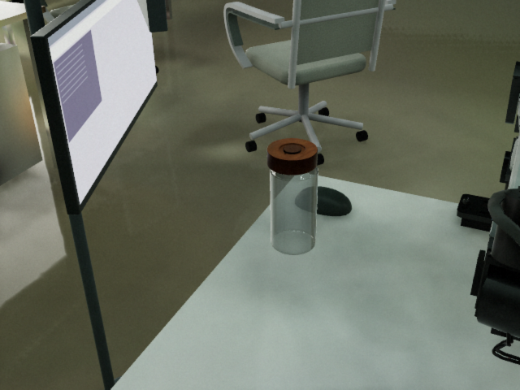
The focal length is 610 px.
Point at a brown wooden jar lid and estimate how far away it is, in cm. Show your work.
Position in the image: (279, 155)
Edge pixels: (267, 156), (317, 156)
Span in the image = 317 - 267 = 50 px
True span ≈ 7.7 cm
Distance from the camera = focal length * true span / span in the image = 610 * 7.7 / 50 = 93.9 cm
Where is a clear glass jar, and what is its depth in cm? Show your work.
Position in the image: (286, 188)
Edge pixels: (270, 210), (316, 210)
Span in the image = 316 - 270 = 46 px
True span ≈ 7.4 cm
Distance from the camera = focal length * true span / span in the image = 610 * 7.4 / 46 = 98.1 cm
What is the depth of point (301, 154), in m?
0.935
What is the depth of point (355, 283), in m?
0.945
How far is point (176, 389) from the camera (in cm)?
77.1
